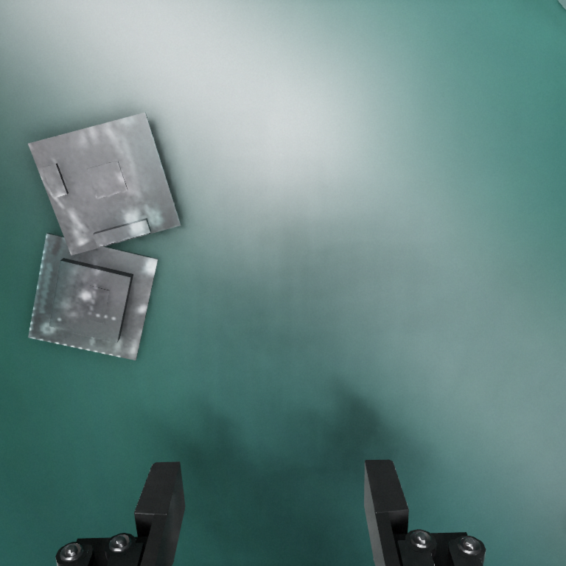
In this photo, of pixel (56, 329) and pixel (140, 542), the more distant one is pixel (56, 329).
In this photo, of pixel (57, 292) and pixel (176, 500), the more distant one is pixel (57, 292).
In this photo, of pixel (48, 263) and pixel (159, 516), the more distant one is pixel (48, 263).
